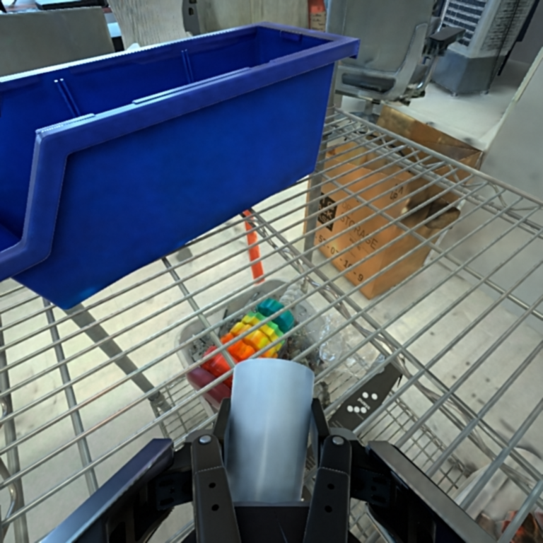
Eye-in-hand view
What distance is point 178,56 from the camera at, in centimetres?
29.4

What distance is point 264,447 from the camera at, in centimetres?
14.0

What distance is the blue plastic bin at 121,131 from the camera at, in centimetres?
17.9

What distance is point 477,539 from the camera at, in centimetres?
8.5

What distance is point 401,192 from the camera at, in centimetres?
79.1

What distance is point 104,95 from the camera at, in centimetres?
26.8

